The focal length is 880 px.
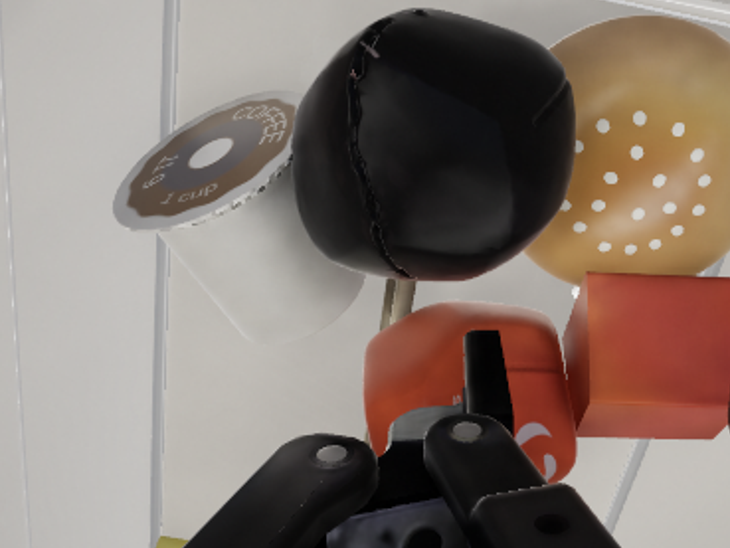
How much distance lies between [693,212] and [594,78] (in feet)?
0.130

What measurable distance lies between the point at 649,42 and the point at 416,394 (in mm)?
96

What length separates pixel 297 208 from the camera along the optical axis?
0.622ft

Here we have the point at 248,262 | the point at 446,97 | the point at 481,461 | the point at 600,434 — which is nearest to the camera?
the point at 481,461

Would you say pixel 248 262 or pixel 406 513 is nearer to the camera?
pixel 406 513

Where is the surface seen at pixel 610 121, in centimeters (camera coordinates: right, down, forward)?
(5.5, -3.4, 19.4)

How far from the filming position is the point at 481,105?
15.9 cm

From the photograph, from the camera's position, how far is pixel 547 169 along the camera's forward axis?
166 millimetres

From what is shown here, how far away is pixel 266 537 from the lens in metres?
0.099

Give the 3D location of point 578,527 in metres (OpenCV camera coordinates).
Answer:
(0.023, 0.027, 0.090)

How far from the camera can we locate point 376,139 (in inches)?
6.26

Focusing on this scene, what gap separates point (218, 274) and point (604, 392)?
0.309ft

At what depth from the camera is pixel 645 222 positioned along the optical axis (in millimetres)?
202

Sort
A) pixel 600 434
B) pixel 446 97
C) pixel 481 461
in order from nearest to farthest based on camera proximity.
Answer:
pixel 481 461, pixel 446 97, pixel 600 434

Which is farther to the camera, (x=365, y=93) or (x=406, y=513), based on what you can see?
(x=365, y=93)

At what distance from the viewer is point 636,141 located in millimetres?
194

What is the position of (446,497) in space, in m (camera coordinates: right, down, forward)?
(0.010, 0.029, 0.111)

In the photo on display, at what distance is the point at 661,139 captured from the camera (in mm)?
193

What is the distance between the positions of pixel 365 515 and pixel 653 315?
4.74 inches

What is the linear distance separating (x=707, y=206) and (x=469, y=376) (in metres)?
0.092

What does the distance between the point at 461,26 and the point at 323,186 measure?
4.1 centimetres

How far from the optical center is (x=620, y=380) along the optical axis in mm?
205

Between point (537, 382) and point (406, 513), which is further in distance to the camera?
point (537, 382)
